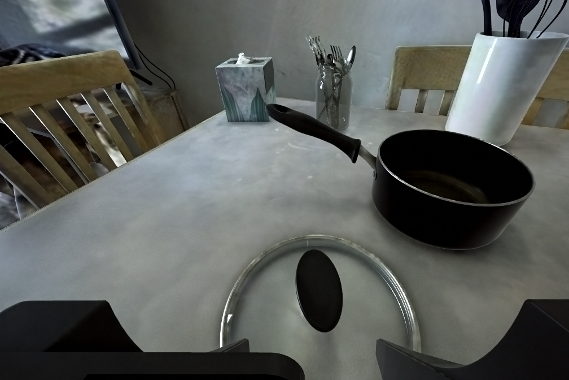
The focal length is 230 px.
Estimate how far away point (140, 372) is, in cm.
3.2
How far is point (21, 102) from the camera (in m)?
0.58
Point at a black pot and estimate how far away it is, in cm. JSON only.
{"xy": [464, 212], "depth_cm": 22.3}
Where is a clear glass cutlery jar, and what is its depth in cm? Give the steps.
Location: (331, 111)
Opposite edges: (315, 97), (351, 97)
Apparent span = 351 - 315 = 36 px
Physical span ≈ 7.6 cm
Depth = focal length * physical span / apparent span = 230 * 7.6 / 36 = 48.6 cm
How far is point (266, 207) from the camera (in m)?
0.34
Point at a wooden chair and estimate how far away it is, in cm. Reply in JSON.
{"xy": [18, 85], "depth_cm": 58.0}
